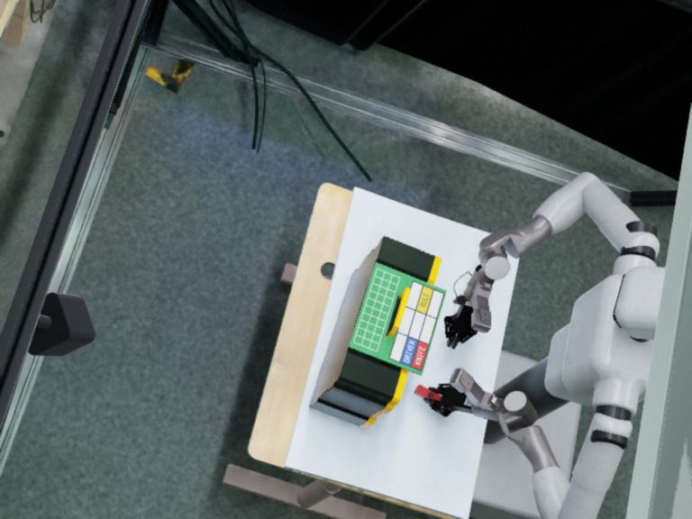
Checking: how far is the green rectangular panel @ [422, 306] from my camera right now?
3.24 m
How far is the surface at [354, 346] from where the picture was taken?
3.16 m
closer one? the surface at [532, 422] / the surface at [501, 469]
the surface at [532, 422]
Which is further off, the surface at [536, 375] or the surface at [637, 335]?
the surface at [536, 375]
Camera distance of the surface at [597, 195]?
3.35 m
